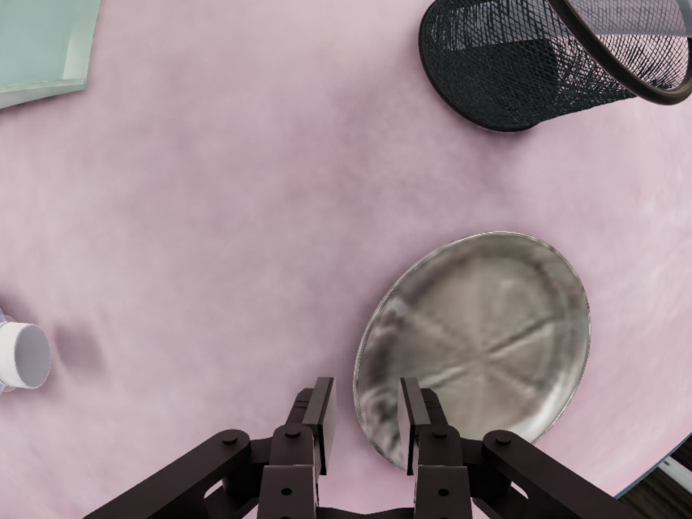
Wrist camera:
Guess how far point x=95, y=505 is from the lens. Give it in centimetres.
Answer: 16.0 centimetres
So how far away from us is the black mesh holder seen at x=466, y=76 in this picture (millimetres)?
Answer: 130 millimetres
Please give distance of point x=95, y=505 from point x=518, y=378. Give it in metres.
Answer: 0.285 metres
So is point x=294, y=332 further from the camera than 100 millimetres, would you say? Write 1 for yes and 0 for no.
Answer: 1
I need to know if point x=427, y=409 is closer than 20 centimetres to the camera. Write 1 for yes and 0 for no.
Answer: 1
